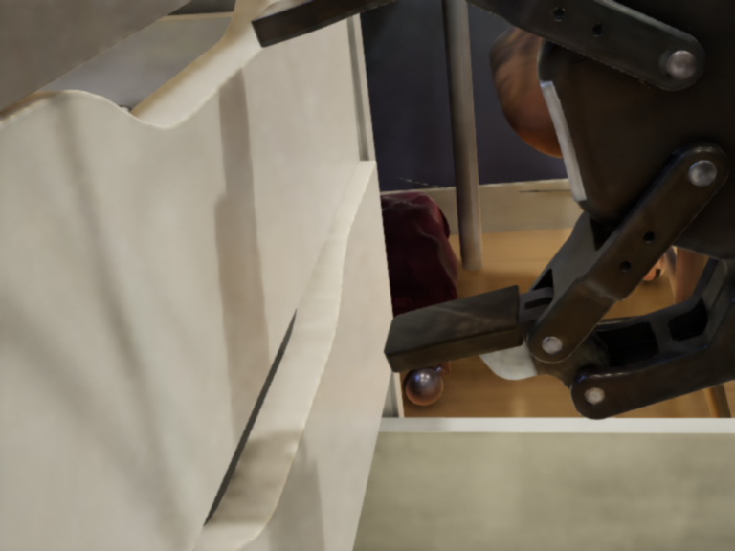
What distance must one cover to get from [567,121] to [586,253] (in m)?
0.04

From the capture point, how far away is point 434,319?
0.788 ft

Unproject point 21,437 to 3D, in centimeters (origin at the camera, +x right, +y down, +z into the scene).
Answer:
(-4.8, 2.3, 12.2)

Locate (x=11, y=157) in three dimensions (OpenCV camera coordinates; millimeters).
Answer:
(-49, -16, 120)

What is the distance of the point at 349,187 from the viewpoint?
1.218 ft

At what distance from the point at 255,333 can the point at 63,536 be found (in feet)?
0.34

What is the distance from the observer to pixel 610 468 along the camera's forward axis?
0.44 metres

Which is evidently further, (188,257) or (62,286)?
(188,257)

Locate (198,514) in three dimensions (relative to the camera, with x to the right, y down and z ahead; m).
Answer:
(-0.037, 0.052, 0.190)

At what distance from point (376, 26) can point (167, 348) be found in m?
1.45

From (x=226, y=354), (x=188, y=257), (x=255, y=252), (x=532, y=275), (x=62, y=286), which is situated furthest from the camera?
(x=532, y=275)

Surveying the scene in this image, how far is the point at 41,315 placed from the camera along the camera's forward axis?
0.13 metres

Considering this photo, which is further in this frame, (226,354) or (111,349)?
(226,354)

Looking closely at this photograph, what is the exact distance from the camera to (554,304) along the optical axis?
21.9cm

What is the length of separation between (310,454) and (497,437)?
7.66 inches

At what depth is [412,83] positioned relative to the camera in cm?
158.6

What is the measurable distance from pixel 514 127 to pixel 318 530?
2.106ft

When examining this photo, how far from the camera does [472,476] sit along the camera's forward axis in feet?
1.49

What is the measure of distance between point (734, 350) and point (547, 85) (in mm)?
82

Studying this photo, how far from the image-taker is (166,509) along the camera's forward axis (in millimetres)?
172

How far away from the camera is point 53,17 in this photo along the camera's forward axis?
0.13m

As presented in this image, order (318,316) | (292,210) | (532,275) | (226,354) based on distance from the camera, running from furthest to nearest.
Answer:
1. (532,275)
2. (318,316)
3. (292,210)
4. (226,354)
